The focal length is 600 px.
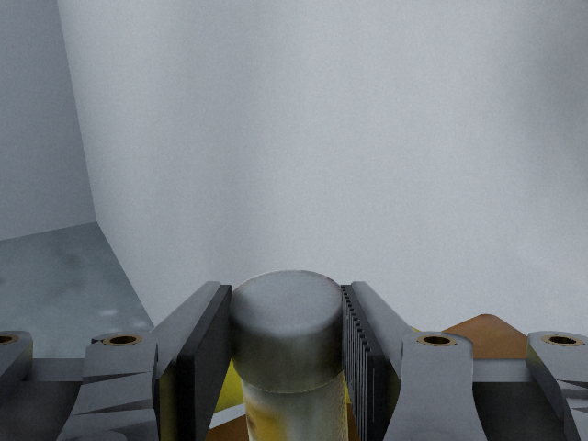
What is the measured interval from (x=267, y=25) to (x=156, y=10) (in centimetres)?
40.2

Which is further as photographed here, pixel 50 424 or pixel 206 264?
pixel 206 264

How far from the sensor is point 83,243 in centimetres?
201.5

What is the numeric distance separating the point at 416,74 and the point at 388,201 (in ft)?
0.35

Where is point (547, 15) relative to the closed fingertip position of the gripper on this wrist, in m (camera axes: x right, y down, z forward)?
(0.132, -0.133, 0.143)

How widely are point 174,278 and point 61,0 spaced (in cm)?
105.7

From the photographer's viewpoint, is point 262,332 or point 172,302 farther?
point 172,302

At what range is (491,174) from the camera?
14.43 inches

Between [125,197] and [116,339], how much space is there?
4.925ft

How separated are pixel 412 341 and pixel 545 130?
26.9 cm

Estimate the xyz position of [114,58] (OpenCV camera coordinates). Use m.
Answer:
(-0.386, -0.348, 1.285)

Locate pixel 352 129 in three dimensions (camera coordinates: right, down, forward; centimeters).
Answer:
(4.9, -7.6, 49.7)

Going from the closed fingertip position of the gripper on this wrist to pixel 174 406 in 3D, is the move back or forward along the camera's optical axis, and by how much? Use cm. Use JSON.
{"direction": "back", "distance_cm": 6.4}

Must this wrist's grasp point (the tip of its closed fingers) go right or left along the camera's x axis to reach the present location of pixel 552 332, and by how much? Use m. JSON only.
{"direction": "right", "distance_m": 0.044}

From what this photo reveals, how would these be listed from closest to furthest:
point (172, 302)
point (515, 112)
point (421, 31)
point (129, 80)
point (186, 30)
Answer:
point (515, 112) < point (421, 31) < point (186, 30) < point (129, 80) < point (172, 302)

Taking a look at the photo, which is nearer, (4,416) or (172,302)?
(4,416)

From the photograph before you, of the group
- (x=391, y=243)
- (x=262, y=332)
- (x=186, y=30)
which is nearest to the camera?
(x=262, y=332)

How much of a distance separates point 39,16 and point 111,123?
638 mm

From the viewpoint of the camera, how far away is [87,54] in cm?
157.5

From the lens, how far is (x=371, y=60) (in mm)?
452

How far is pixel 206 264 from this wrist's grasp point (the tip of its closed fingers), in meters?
0.84

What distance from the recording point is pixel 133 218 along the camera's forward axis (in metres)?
1.49

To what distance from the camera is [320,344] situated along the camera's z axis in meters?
0.15

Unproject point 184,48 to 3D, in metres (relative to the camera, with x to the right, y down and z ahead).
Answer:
(-0.155, -0.244, 0.846)

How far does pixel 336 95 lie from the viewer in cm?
50.8

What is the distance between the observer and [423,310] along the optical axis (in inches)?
18.24

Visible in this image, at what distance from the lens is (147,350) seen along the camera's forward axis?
0.287 feet
